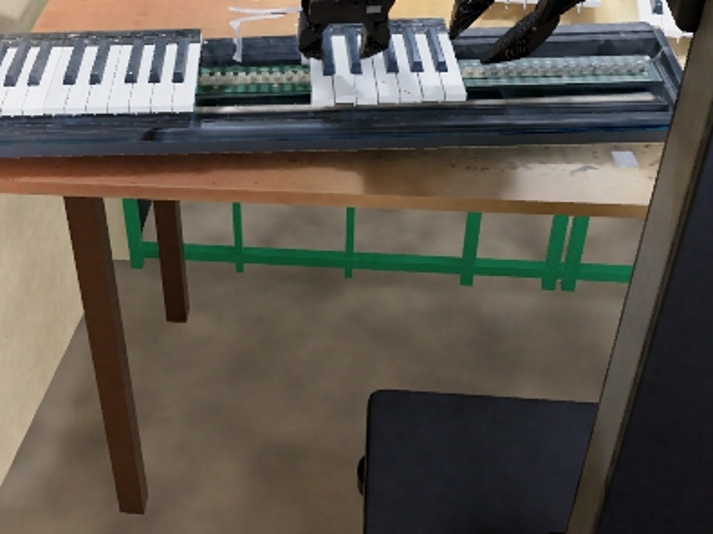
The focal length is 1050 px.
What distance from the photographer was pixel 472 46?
1282 millimetres

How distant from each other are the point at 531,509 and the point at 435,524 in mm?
125

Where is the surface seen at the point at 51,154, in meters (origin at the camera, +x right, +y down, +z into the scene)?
(-0.345, -0.128, 1.161)

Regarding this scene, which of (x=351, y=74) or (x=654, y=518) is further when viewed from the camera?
(x=351, y=74)

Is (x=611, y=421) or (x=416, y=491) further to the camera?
(x=416, y=491)

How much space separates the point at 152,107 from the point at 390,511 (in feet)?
1.983

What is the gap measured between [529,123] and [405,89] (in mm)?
141

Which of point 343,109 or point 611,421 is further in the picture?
point 343,109

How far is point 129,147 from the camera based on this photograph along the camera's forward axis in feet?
3.794

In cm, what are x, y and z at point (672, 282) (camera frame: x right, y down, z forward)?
(24.0, 1.1, 84.4)

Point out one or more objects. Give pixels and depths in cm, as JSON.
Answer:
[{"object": "green metal grille", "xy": [417, 262], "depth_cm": 211.7}]

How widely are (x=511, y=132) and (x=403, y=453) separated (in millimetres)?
492

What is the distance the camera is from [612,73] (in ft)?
4.065

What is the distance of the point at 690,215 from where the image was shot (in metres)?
0.802

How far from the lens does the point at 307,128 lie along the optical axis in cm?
115.9

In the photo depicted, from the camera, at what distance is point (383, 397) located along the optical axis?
4.990 feet

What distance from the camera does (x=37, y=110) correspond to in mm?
1125

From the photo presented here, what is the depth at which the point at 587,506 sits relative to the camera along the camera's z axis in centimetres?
108.0
